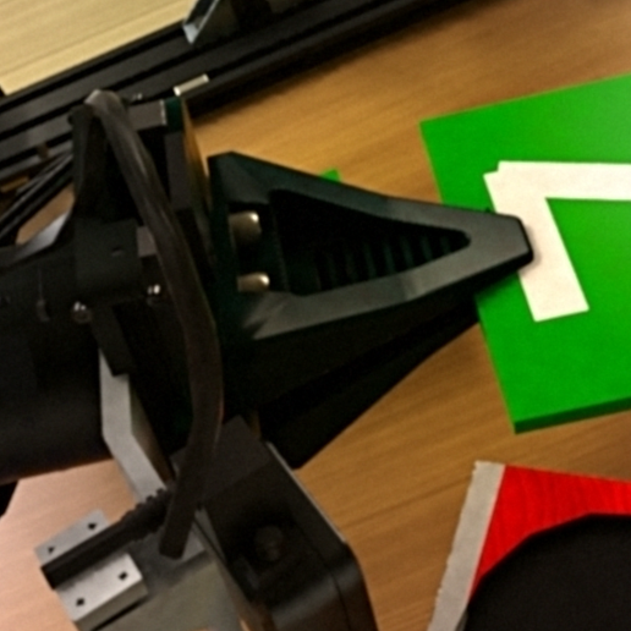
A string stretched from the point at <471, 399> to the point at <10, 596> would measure 226 mm.
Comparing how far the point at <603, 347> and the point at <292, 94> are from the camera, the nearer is the point at <603, 347>.
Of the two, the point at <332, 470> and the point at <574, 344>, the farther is the point at <332, 470>.
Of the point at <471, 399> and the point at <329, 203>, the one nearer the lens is the point at <329, 203>.
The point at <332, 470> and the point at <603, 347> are 310 mm apart.
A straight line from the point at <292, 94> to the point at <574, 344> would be 441 mm long.
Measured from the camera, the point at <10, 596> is 596 mm away.
